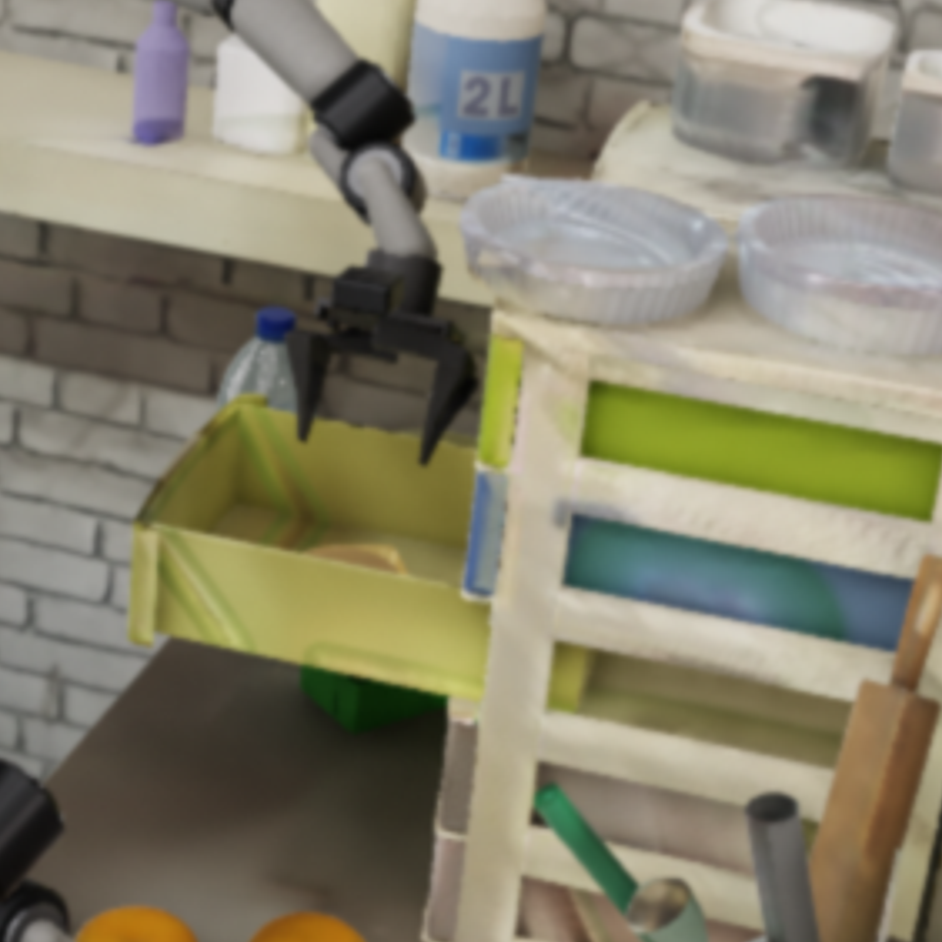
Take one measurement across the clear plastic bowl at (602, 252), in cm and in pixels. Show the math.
Physical size ~ 16.5 cm
Edges: (461, 232), (717, 269)
Size in pixels = sqrt((717 - 461)**2 + (269 - 232)**2) = 259 px
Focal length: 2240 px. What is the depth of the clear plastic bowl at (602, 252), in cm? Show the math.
Depth = focal length * physical size / size in pixels = 2240 * 16.5 / 259 = 142.7 cm
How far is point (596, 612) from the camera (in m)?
1.48
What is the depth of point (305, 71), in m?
1.69
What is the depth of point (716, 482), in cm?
143.1
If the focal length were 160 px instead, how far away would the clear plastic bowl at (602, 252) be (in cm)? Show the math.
Depth = focal length * physical size / size in pixels = 160 * 16.5 / 259 = 10.2 cm
